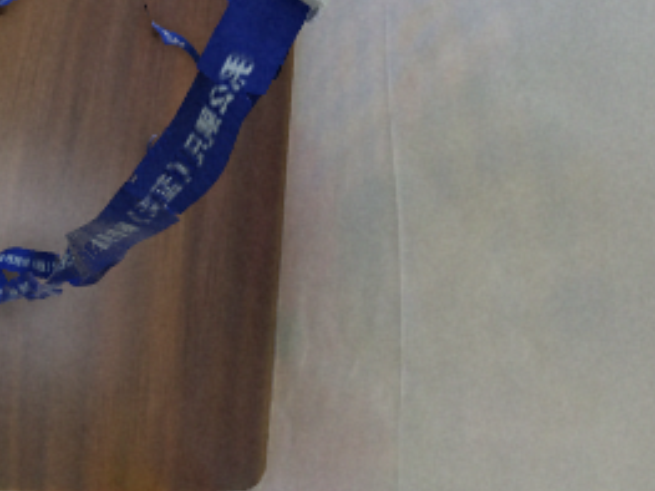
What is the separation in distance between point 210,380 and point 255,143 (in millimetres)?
255

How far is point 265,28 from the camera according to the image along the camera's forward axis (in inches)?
5.64

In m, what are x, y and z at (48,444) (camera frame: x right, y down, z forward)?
(-0.249, 0.184, 0.473)

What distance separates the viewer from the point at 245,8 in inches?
5.63

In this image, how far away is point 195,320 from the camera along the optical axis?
570mm

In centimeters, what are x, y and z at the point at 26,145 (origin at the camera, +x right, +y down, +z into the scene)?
(-27.7, -9.1, 48.9)

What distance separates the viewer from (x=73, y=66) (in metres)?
0.521

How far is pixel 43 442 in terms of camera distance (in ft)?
1.544

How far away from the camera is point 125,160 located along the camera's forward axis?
0.545m

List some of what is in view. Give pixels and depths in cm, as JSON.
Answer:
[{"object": "blue lanyard", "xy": [225, 93], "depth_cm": 14.2}]

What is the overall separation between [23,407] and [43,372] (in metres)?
0.037

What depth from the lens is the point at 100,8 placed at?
541mm

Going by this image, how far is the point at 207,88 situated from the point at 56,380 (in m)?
0.434

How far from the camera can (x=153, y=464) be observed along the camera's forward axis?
52.7 centimetres

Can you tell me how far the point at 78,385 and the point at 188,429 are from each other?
0.389ft
